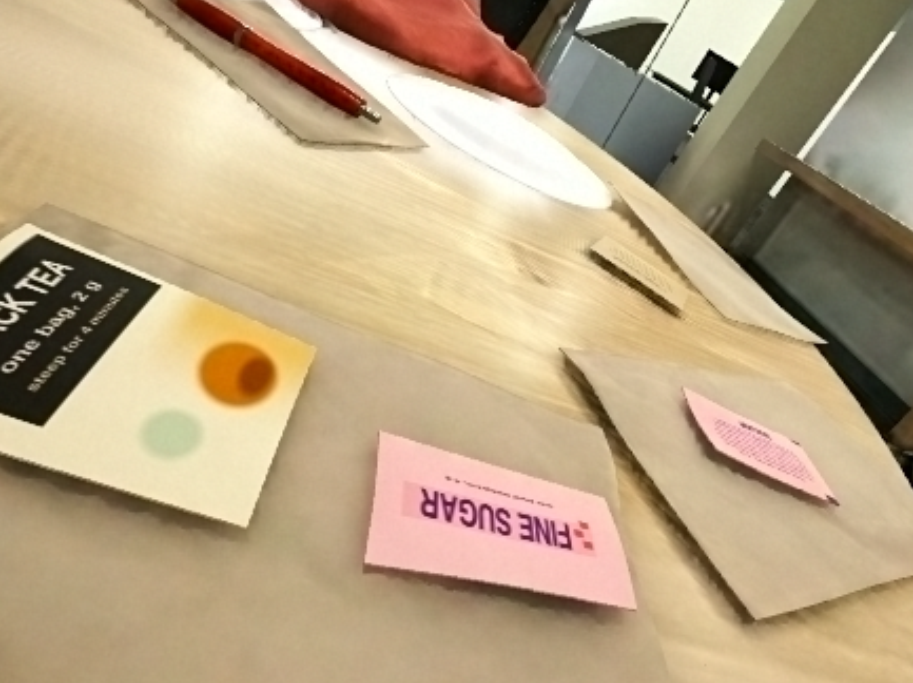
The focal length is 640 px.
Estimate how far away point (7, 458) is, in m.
0.103
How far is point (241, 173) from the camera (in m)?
0.229
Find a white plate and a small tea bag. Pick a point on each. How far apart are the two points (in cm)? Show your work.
White plate: at (429, 104), depth ≈ 43.5 cm
Small tea bag: at (205, 386), depth ≈ 12.8 cm
Gap across the image ≈ 13.5 cm
Depth gap = 43.5 - 12.8 = 30.7 cm
Distance = √(gap across the image² + depth gap²) = √(13.5² + 30.7²) = 33.5 cm
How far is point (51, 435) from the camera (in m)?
0.104
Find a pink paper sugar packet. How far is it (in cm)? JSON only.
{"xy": [728, 435], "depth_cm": 23.1}
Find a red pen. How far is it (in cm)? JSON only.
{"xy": [192, 3], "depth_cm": 33.0}
